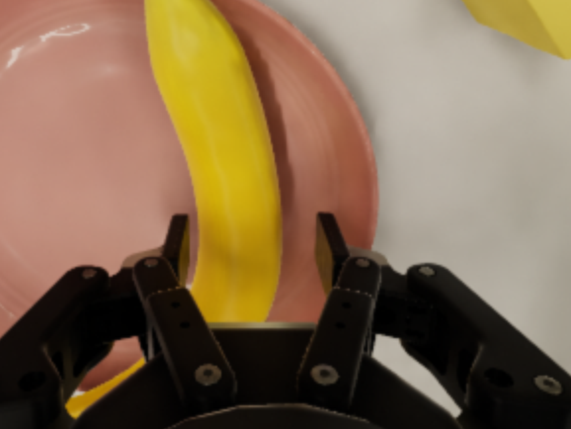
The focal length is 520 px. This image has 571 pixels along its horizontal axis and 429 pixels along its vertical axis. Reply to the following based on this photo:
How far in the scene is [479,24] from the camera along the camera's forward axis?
0.672 ft

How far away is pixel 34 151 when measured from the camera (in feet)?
0.692

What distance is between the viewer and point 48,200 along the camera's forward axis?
0.224 metres

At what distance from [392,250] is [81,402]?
0.508 ft

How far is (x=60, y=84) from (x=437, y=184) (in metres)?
0.170

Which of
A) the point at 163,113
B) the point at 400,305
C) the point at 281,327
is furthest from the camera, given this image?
the point at 163,113

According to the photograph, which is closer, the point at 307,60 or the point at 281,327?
the point at 281,327

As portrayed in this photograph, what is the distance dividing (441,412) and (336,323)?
0.029m

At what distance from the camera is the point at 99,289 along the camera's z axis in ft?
0.508

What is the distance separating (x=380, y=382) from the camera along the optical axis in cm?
12.9

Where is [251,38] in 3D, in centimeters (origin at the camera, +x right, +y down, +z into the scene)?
(-1.3, -6.6, 18.6)

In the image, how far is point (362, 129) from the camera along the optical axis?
192 mm

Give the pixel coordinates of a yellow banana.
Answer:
(244, 248)

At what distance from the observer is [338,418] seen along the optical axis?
85mm

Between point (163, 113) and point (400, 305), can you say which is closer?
point (400, 305)

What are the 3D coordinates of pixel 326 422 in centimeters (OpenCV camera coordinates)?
(0.5, 2.9, 8.3)

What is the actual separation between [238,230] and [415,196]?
0.091 m

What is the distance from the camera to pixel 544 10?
0.144 metres
